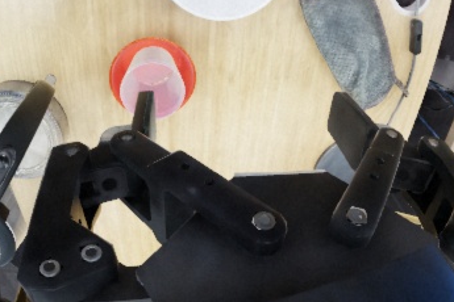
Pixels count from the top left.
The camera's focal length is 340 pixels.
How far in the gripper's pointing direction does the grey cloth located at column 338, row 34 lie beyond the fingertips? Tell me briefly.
28.9 centimetres from the fingertips.

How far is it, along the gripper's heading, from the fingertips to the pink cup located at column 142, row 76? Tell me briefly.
28.4 centimetres forward.

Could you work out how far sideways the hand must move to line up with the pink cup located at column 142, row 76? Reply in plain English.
For the pink cup located at column 142, row 76: 8.1 centimetres left.

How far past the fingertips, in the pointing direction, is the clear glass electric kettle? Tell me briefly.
6.3 centimetres from the fingertips.

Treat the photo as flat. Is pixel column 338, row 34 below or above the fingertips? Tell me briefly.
In the photo, pixel column 338, row 34 is above the fingertips.

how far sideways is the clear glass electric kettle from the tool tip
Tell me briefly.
Roughly 19.6 centimetres left for the clear glass electric kettle.

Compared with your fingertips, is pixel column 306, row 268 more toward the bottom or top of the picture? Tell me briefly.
Pixel column 306, row 268 is nearer the bottom of the picture than the fingertips.

